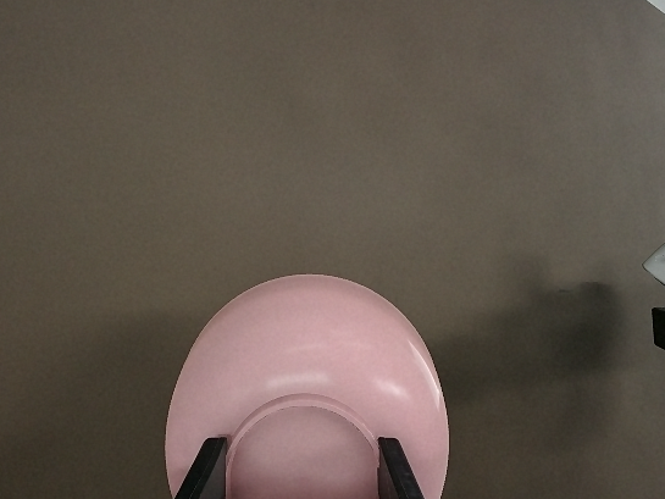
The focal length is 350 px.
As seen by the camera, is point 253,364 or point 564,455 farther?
point 564,455

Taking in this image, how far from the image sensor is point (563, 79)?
17.65 inches

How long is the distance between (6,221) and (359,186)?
235mm

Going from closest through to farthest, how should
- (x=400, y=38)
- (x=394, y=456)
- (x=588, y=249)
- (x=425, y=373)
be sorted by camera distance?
(x=394, y=456) → (x=425, y=373) → (x=400, y=38) → (x=588, y=249)

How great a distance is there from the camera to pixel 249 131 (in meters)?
0.25

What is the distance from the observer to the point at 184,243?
0.751 ft

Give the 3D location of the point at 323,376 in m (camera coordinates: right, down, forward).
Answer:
(-0.003, 0.040, 0.114)

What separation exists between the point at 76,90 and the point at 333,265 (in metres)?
0.21

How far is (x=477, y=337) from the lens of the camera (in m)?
0.37

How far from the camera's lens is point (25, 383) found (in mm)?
188

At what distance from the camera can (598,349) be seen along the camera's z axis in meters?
0.47

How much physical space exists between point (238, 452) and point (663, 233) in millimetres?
708

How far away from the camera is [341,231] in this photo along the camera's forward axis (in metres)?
0.29

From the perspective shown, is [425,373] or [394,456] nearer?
[394,456]

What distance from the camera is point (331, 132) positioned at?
11.19 inches

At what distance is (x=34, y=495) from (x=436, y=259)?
32.5cm

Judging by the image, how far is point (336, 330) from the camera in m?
0.12

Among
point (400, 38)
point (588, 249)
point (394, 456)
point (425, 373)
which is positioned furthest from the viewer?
point (588, 249)

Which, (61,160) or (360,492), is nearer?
(360,492)

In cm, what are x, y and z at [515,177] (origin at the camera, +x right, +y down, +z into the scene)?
(20.0, -8.1, 39.9)

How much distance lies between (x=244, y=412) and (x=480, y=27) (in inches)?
17.01

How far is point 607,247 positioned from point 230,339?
1.773 ft

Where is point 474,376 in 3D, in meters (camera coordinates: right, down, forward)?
(0.136, 0.123, 0.363)
